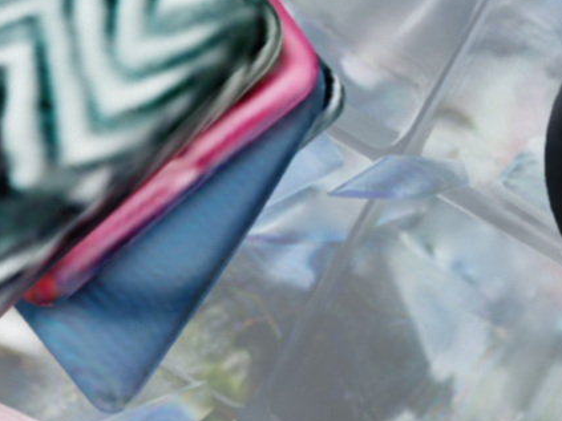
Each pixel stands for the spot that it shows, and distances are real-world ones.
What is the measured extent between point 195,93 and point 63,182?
0.180 feet

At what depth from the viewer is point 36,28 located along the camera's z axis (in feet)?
0.86

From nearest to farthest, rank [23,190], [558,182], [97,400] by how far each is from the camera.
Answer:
[23,190], [97,400], [558,182]

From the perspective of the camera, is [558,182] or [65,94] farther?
[558,182]

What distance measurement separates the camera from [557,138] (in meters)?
0.34

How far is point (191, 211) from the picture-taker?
30.2 cm

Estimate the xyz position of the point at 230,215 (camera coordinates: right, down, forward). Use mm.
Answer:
(-21, 2, 303)

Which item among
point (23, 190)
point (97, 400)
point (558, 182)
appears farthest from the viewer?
point (558, 182)

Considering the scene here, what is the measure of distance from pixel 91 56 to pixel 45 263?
7.4cm

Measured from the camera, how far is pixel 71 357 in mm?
291

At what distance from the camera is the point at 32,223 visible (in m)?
0.25

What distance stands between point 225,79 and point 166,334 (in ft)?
0.34

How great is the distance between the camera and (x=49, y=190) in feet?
0.83

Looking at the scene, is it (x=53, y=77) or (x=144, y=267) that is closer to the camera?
(x=53, y=77)

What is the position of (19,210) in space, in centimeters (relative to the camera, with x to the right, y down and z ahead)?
(-8.9, 0.0, 25.0)

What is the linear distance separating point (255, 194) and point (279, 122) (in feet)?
0.10

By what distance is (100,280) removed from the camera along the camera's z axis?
0.968 ft

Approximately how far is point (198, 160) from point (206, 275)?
1.86 inches

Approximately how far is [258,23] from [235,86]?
24 millimetres

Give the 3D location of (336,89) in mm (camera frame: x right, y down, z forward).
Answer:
(25, -53, 327)

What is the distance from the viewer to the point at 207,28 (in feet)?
0.85

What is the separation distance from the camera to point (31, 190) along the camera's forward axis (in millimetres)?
251
